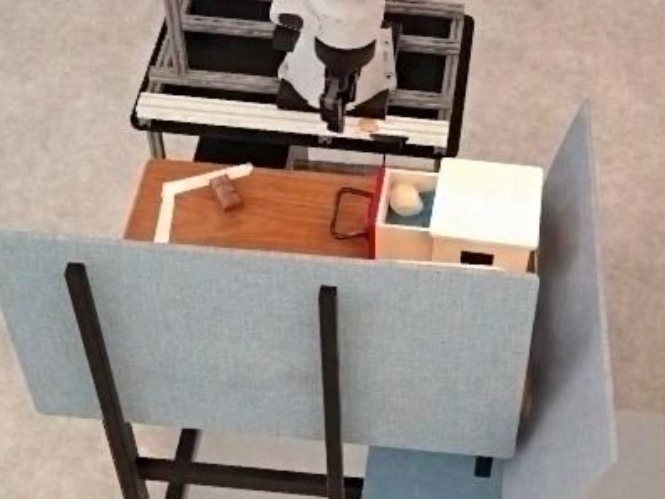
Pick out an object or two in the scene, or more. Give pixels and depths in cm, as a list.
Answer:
- red fronted drawer (422,245): 192.2 cm

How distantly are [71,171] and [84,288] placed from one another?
1.372 metres

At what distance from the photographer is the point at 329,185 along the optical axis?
207.2cm

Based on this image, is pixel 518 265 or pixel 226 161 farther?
pixel 226 161

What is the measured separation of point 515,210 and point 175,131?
59.7 cm

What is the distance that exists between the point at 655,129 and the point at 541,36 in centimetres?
39.4

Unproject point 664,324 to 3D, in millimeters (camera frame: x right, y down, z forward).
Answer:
(663, 149, 2708)

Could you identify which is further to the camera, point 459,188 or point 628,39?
point 628,39

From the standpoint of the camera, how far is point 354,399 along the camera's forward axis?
5.984 feet

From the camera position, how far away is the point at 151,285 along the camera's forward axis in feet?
5.552

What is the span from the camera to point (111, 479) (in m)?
2.514

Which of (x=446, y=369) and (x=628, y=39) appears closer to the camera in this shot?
(x=446, y=369)

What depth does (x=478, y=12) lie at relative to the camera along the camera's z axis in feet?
10.929

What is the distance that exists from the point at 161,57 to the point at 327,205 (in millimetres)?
432

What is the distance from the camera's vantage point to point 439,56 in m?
2.292

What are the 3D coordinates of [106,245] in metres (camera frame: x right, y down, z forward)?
(-0.266, -0.005, 1.644)

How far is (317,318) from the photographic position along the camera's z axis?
5.575 ft

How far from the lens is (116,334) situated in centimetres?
178.1
